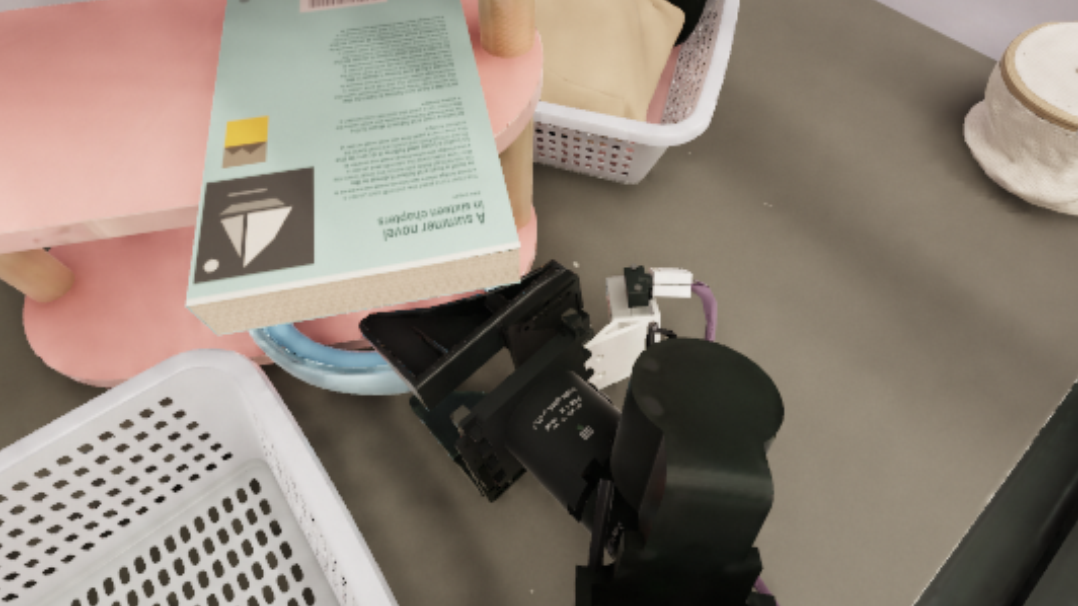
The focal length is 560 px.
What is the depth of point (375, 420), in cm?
40.0
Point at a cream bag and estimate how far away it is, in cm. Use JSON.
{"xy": [1048, 98], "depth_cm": 44.7}
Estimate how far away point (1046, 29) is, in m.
0.494
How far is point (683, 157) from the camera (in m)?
0.529
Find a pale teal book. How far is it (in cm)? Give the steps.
Pixel: (386, 167)
Edge pixels: (204, 165), (487, 116)
Span in pixels = √((487 − 204)² + (165 − 116)²) = 287 px
Actual span ≈ 12.5 cm
Depth = focal length × actual span ÷ span in pixels = 560 × 12.5 ÷ 287 = 24.4 cm
